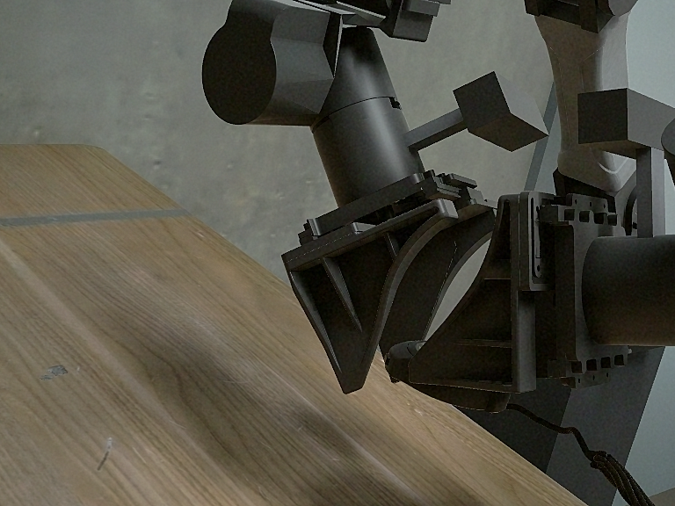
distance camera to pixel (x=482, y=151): 1.653 metres.
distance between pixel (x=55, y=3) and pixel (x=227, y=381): 0.574 metres.
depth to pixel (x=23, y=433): 0.651 metres.
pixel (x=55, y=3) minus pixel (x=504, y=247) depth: 0.597 metres.
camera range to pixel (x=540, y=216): 0.532 metres.
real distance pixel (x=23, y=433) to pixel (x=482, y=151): 1.120 metres.
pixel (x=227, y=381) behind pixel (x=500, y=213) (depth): 0.230 metres.
